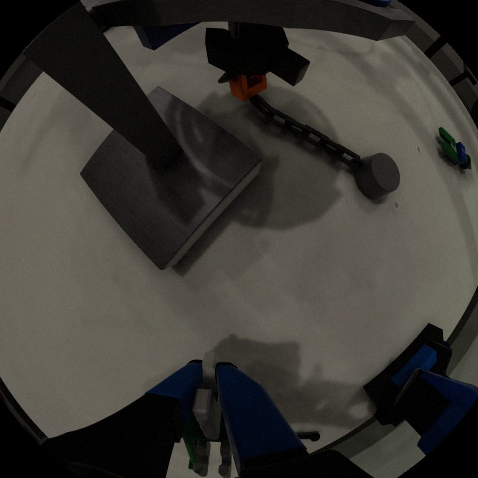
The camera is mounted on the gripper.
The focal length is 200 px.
you're the gripper. is the grey cylinder @ (373,173) less than 8.6 inches from your fingertips? Answer yes or no.

yes

you're the gripper. is the green blue toy @ (443,147) less than 7 inches from your fingertips? Answer yes or no.

no

you're the gripper. is the stand @ (155,199) less than 2 inches from your fingertips? Answer yes or no.

no

